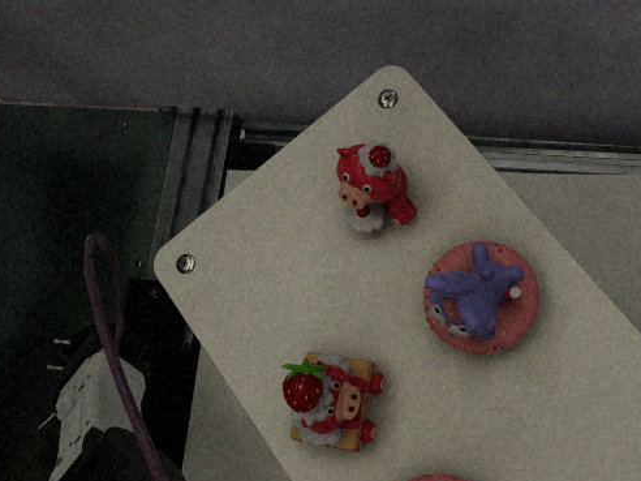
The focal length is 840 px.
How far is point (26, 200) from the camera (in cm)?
97.7
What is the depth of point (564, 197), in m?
0.82
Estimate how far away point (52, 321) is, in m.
0.93
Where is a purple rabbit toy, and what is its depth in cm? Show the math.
Location: (478, 295)
Edge pixels: (423, 297), (539, 297)
Size in the image = 539 - 423 = 116 px
Physical size ≈ 6.2 cm
Distance from the camera = focal length × physical size / size in the image = 840 × 6.2 / 116 = 44.9 cm
